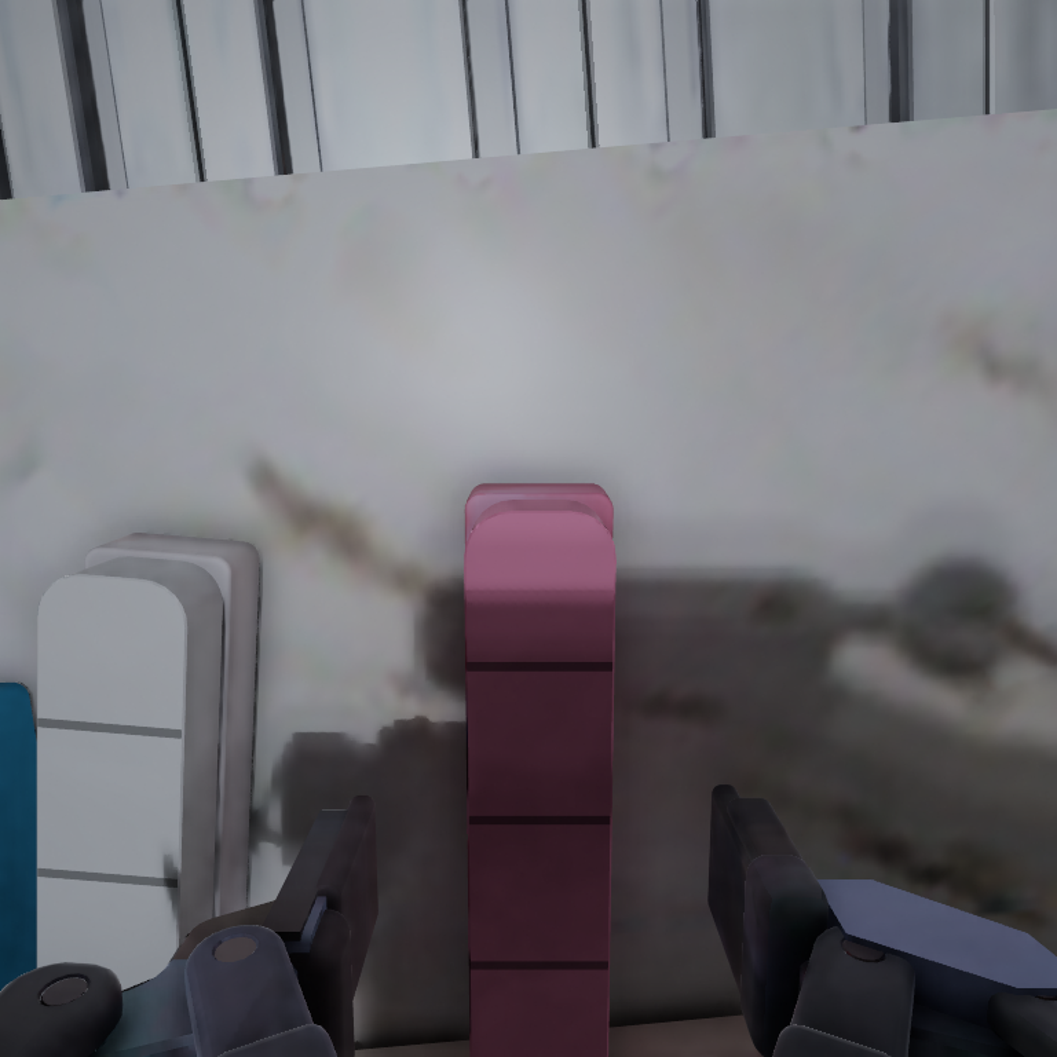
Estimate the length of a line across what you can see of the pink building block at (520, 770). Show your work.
True span ~ 2.9 cm
Edge pixels: (466, 770), (612, 770)
Apparent span = 612 - 466 = 146 px
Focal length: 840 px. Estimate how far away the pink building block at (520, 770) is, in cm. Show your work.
Depth = focal length * true span / apparent span = 840 * 2.9 / 146 = 16.7 cm
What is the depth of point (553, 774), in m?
0.17
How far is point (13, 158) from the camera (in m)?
0.19
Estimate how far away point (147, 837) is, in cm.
16.9
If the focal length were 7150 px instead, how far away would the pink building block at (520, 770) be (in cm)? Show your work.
Depth = focal length * true span / apparent span = 7150 * 2.9 / 146 = 142.0 cm
